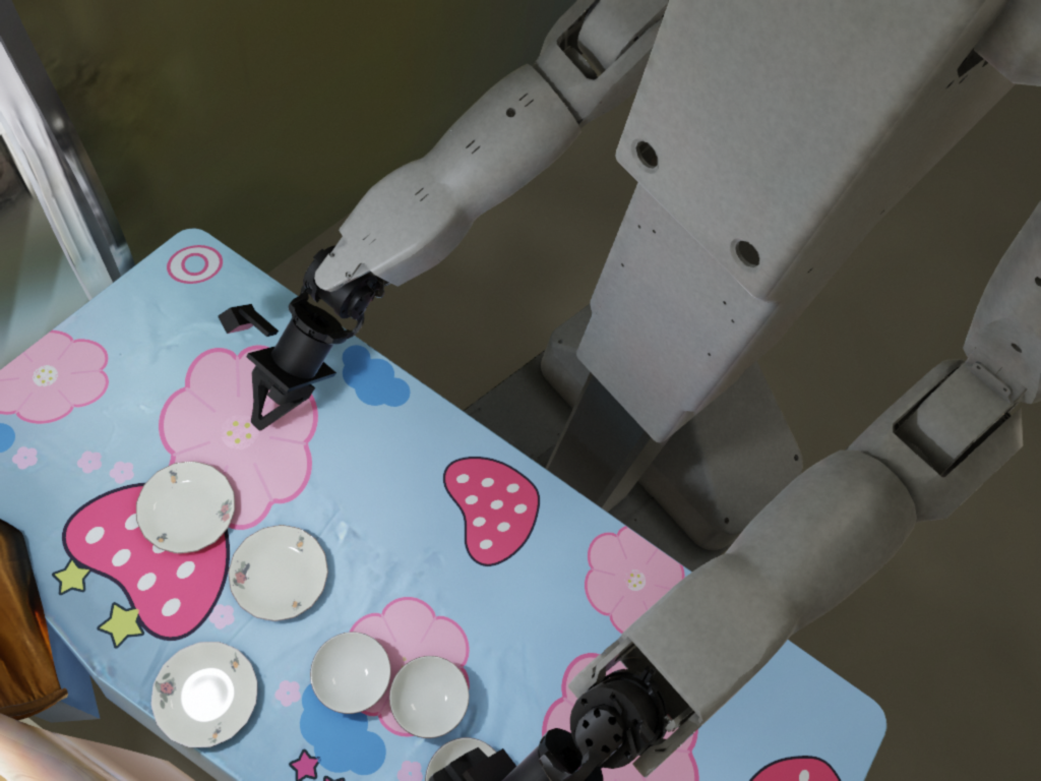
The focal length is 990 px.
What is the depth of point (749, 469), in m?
1.69
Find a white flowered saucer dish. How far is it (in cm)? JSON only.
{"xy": [260, 564], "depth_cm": 119.3}
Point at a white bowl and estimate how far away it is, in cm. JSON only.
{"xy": [416, 704], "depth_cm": 115.0}
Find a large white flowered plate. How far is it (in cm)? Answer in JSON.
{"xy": [196, 519], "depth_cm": 120.4}
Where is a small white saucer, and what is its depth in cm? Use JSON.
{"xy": [197, 688], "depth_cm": 112.8}
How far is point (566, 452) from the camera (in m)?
1.58
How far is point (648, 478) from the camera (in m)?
1.77
